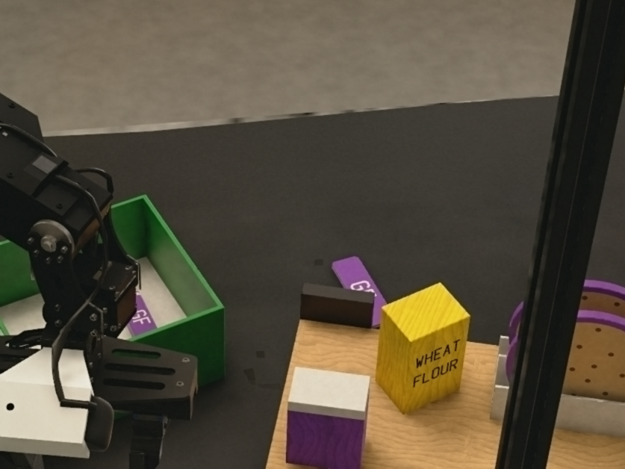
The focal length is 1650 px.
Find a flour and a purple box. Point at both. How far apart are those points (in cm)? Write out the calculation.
Flour: at (405, 355), depth ≈ 114.1 cm
Purple box: at (315, 414), depth ≈ 110.3 cm
Difference in the image plane ≈ 7.1 cm
Depth difference = 114.1 - 110.3 = 3.8 cm
Straight-line distance = √(difference in the image plane² + depth difference²) = √(7.1² + 3.8²) = 8.1 cm
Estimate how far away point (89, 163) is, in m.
1.55
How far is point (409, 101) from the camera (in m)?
2.82
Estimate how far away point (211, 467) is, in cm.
129.6
